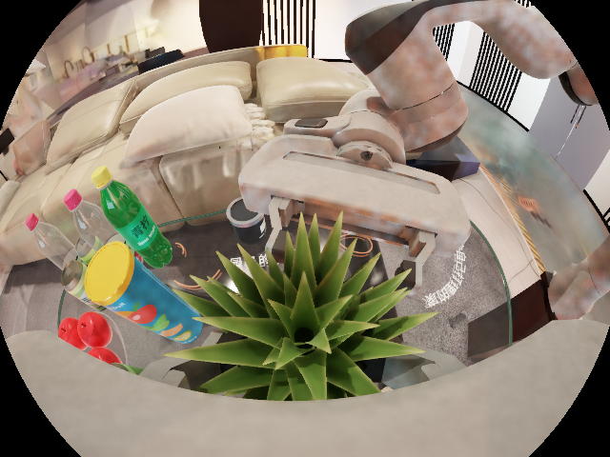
> Is it a move to the right to line the TCP up with the red apple at column 90, row 321? Write 1 for yes and 0 for no.
0
> The blue canister at column 139, row 288: how far in front of the fingers, along the direction the hand points?
94mm
> How far left/right must the TCP travel to sit in line with the blue canister at column 139, row 288?
162mm left
> Teleop check — nudging the hand 100mm forward, would it still be short of the green soda bottle at column 125, row 200? Write 1 for yes and 0 for no.
1
> Work out how much the end effector should move sideways and vertically to point at the green soda bottle at column 125, row 200.
257mm left, 85mm up
> To line the tool tip up with the red apple at column 90, row 321, do you move up or down in the image?
down
